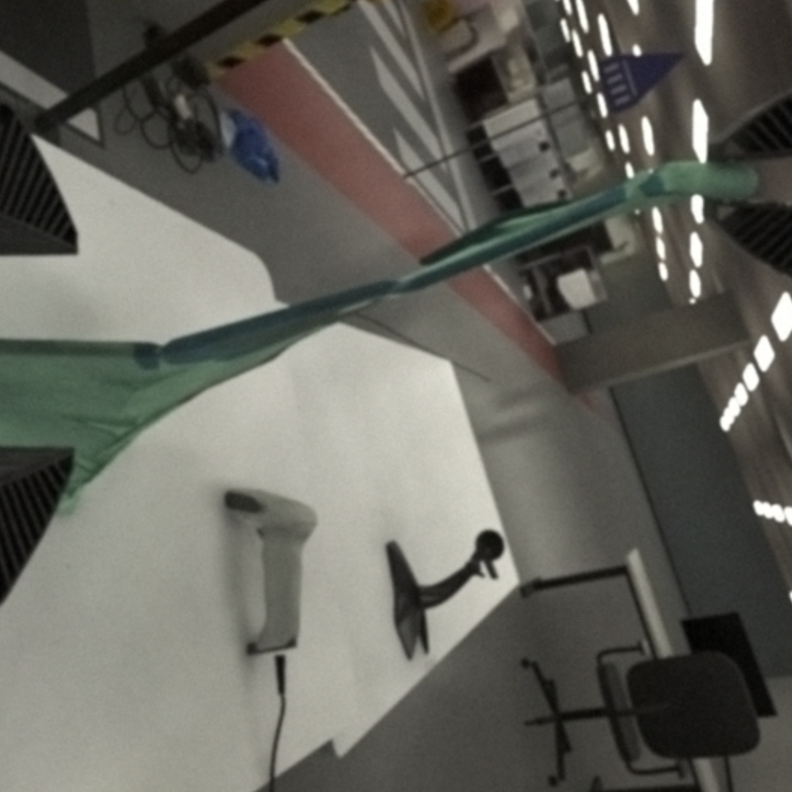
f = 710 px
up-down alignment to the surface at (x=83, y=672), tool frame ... 23.0 centimeters down.
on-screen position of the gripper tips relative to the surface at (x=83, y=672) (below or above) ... Above.
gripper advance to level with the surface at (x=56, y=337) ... 39.3 centimeters.
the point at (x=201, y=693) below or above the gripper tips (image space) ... Below.
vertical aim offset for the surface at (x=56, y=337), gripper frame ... 1.3 centimeters up.
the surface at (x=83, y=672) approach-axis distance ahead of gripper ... 32.0 centimeters.
